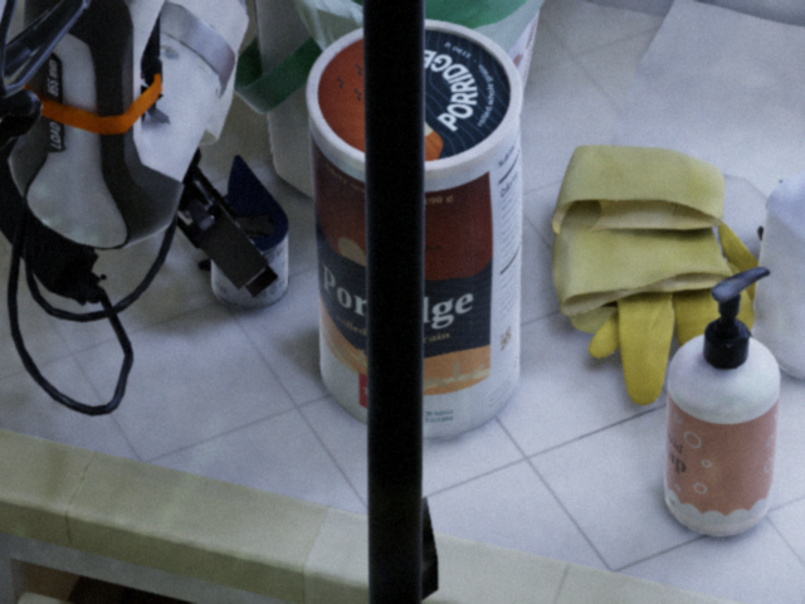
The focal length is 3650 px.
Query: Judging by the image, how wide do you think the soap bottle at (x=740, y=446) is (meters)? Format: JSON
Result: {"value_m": 0.07}
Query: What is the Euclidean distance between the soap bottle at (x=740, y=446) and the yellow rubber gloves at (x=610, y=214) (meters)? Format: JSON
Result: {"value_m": 0.27}
